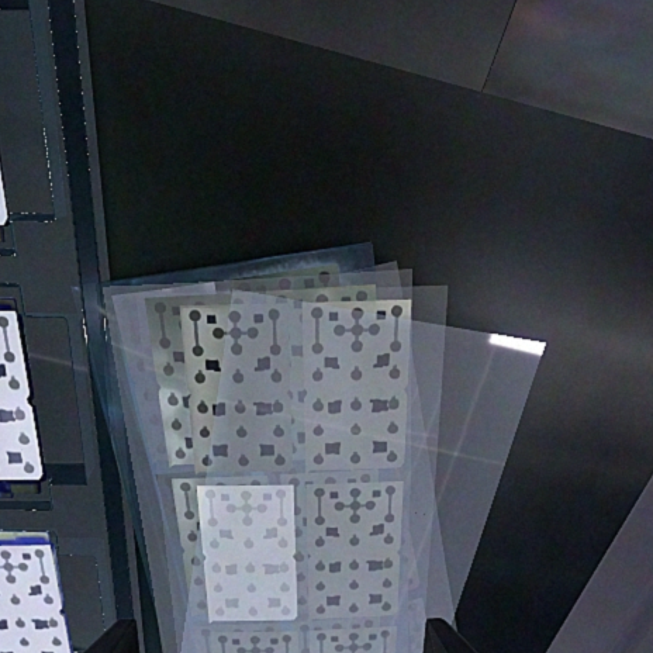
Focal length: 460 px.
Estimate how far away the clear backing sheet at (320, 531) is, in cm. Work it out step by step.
Physical size ≈ 12.6 cm
Endpoints: (201, 514), (475, 554)
Size in pixels = √((475 - 201)² + (554 - 514)²) = 277 px
Depth = focal length × physical size / size in pixels = 460 × 12.6 / 277 = 20.9 cm
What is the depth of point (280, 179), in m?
0.183
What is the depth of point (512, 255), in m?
0.190
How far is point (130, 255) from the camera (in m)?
0.191
